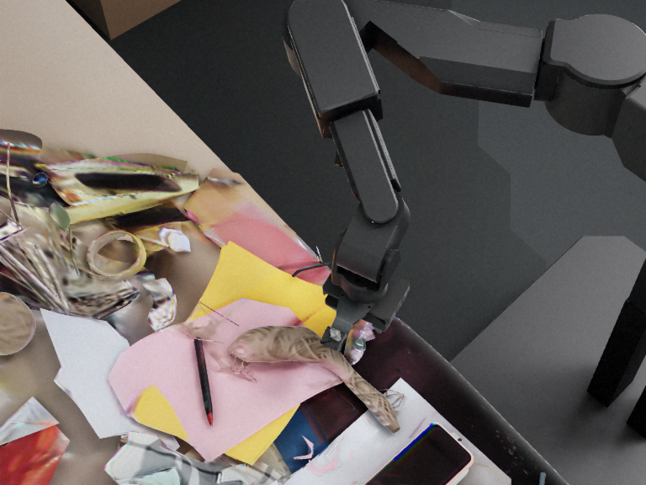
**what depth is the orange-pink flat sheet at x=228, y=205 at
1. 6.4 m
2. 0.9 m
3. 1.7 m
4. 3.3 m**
3.

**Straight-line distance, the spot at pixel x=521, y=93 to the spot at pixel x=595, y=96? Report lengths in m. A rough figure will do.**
0.1 m

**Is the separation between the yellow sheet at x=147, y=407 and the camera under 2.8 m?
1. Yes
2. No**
1.

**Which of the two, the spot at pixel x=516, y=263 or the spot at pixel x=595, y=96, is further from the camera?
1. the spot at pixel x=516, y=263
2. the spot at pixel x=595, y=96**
1.

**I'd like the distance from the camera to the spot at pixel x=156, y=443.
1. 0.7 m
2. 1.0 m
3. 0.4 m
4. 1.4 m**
4.

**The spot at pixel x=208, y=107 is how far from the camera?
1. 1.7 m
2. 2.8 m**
2.

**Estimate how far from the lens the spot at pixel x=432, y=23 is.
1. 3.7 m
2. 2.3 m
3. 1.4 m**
3.

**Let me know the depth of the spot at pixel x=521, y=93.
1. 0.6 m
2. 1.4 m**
2.

